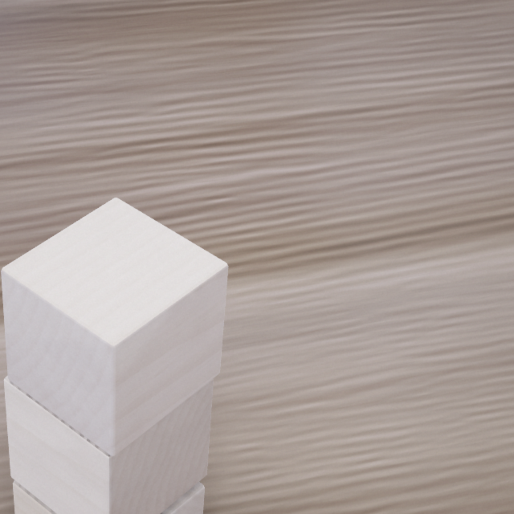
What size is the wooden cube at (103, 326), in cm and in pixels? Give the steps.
Actual span ≈ 4.5 cm
Edges: (22, 390), (202, 249)
Apparent span = √((202 - 22)² + (390 - 249)²) = 229 px
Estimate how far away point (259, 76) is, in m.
0.465
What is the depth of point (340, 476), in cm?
33.3
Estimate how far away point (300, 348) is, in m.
0.366
